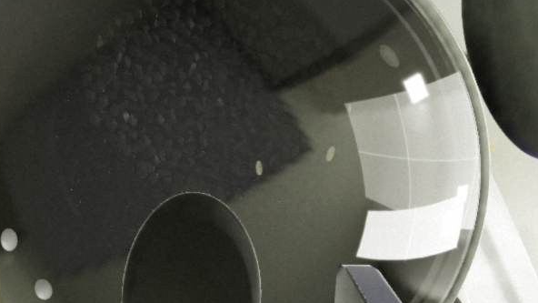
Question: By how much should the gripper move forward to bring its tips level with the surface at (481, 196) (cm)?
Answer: Depth-wise, along the approach, the surface at (481, 196) lies in front of the fingers by 6.3 centimeters.

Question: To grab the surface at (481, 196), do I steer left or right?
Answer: Aligning the TCP with the surface at (481, 196) requires a shift to the right.

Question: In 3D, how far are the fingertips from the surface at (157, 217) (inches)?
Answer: The gap between the jaw tips and the surface at (157, 217) is about 0.7 inches.

